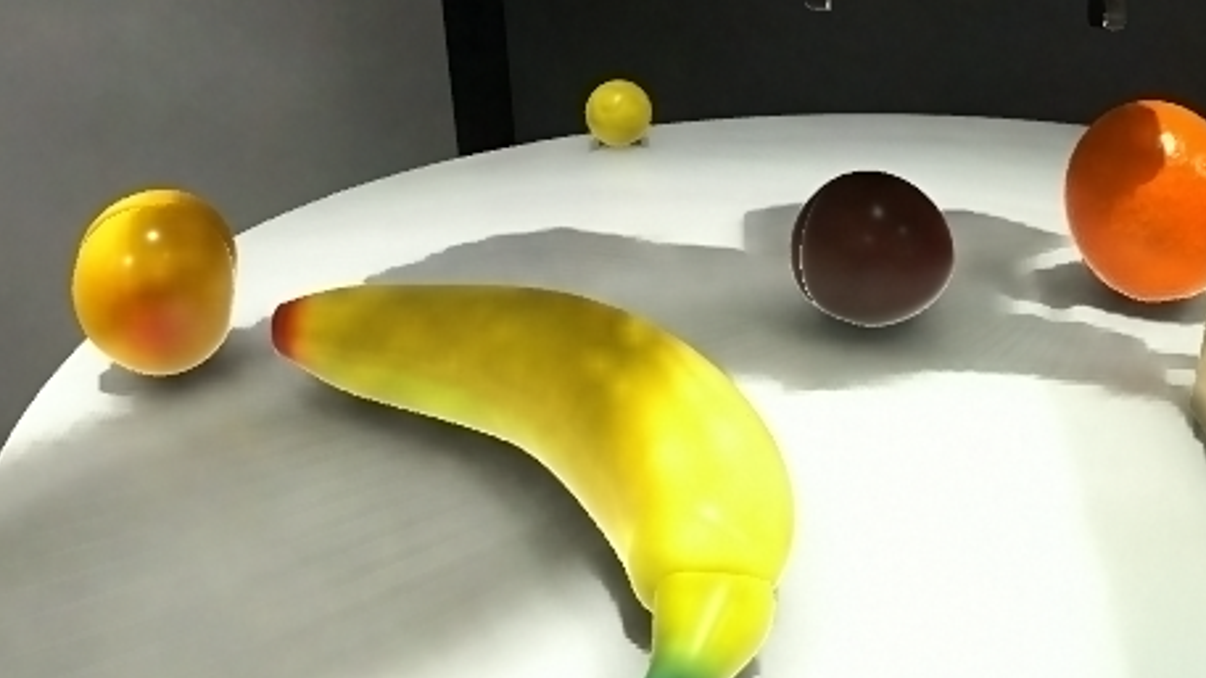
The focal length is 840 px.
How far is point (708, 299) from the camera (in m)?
0.285
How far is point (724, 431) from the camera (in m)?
0.127
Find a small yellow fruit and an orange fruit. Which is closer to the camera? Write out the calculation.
Small yellow fruit: at (608, 114), depth ≈ 62.8 cm
Orange fruit: at (1151, 170), depth ≈ 21.3 cm
Comparison: 21.3 < 62.8
Closer to the camera: orange fruit
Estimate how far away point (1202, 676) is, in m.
0.096
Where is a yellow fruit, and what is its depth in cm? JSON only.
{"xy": [175, 273], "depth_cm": 23.1}
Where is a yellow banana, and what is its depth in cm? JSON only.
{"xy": [682, 518], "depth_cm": 11.6}
